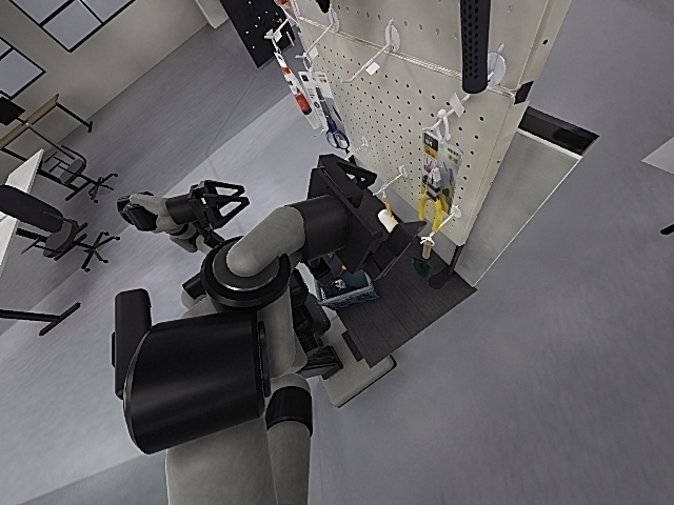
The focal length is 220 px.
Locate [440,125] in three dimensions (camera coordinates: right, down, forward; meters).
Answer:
(0.172, -0.210, 0.365)

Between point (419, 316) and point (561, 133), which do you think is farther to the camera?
point (419, 316)

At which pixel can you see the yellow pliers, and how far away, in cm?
[447,172], 31.1 cm

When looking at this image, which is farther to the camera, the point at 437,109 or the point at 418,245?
the point at 418,245

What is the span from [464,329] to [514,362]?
29.3cm

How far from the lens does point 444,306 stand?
0.776m

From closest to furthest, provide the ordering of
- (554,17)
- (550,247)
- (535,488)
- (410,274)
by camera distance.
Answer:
1. (554,17)
2. (410,274)
3. (535,488)
4. (550,247)

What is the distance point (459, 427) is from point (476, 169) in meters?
1.544

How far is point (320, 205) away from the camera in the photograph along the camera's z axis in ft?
0.648

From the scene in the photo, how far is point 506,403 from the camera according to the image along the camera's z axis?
1250 millimetres

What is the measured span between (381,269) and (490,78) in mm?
248

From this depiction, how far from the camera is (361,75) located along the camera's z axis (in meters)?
0.461

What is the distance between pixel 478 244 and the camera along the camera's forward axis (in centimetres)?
56.1

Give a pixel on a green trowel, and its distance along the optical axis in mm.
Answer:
(422, 269), 665 mm

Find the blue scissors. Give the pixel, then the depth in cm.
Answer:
(324, 103), 51.1 cm

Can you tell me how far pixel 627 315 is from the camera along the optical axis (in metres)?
1.234

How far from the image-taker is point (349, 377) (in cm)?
138.4

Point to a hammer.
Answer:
[475,11]

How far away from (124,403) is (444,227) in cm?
63.3

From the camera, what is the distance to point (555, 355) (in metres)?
1.263

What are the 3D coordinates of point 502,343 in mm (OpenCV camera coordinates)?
(1025, 563, 1360)
